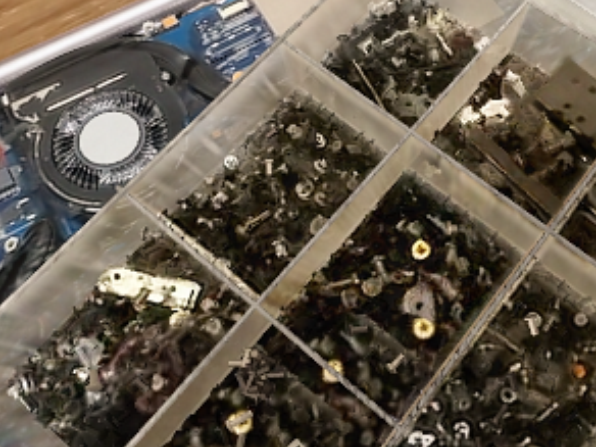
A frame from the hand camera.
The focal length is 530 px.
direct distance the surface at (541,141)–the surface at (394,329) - 7.7 cm
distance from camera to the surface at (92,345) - 15.7 cm
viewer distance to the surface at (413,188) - 15.9 cm
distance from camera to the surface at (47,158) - 19.1 cm
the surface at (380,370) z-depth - 14.1 cm
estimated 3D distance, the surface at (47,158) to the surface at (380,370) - 12.8 cm
